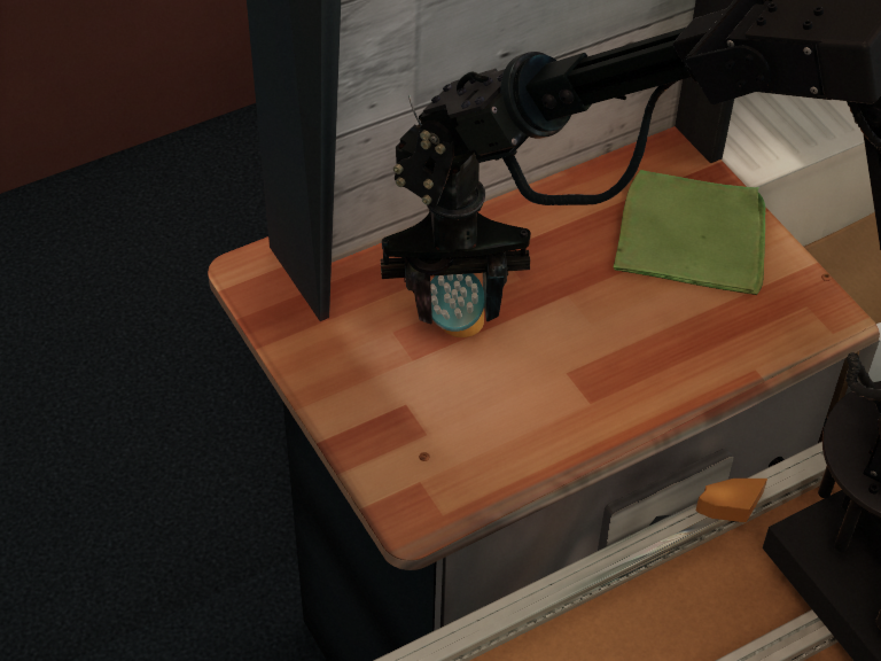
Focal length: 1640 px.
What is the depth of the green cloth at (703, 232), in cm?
123.6
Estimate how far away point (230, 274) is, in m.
1.219
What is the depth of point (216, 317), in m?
1.920
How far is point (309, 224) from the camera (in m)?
1.124
